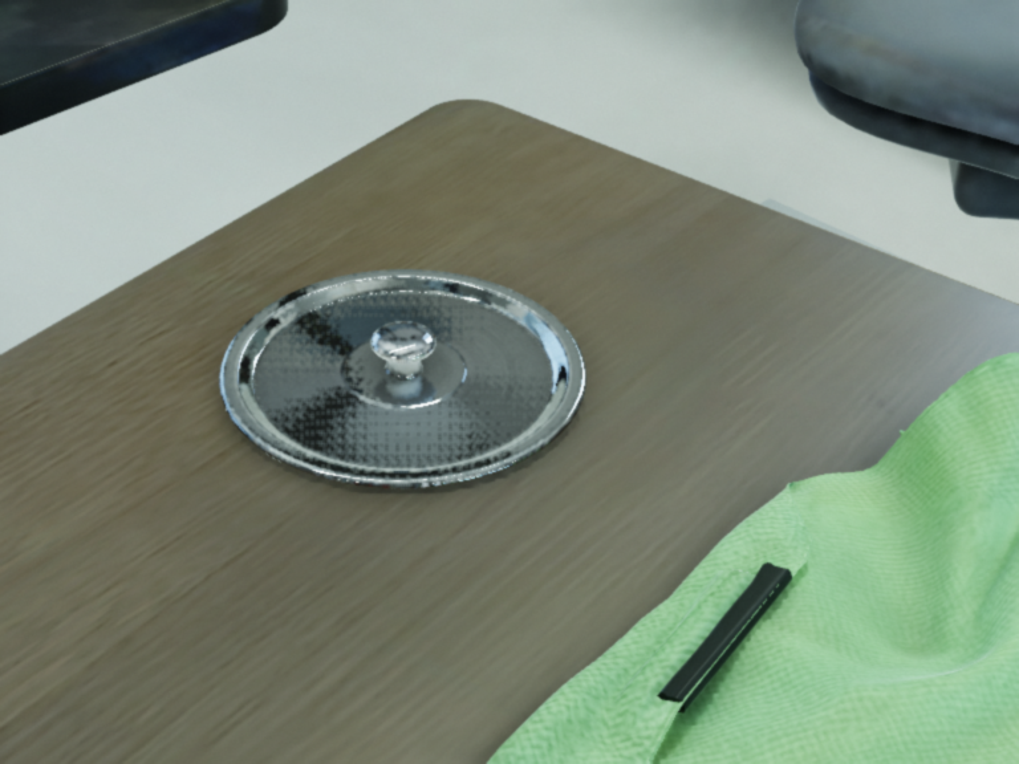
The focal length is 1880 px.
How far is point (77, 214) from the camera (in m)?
1.94
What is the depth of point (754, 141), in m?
2.09
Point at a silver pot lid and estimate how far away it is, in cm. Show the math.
Pixel: (453, 389)
Edges: (219, 379), (586, 379)
Span in pixels = 586 - 219 = 367 px
Physical span ~ 9.8 cm
Depth = focal length * physical span / span in pixels = 1880 * 9.8 / 367 = 50.2 cm
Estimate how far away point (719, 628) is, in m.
0.41
